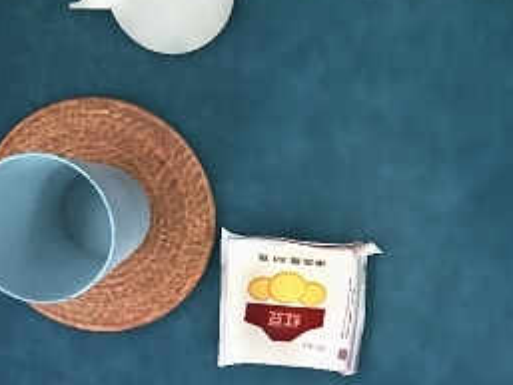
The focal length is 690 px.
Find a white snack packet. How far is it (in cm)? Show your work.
Pixel: (318, 296)
Endpoints: (222, 297), (365, 310)
Size in the image = √((365 - 222)² + (310 - 297)²) = 144 px
Actual size ≈ 9.4 cm
Depth = focal length · actual size / size in the image = 690 · 9.4 / 144 = 45.0 cm
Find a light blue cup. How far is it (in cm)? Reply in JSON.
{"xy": [52, 212], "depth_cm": 44.7}
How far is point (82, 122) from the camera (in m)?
0.449
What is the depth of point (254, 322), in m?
0.445
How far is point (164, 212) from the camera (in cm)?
45.8
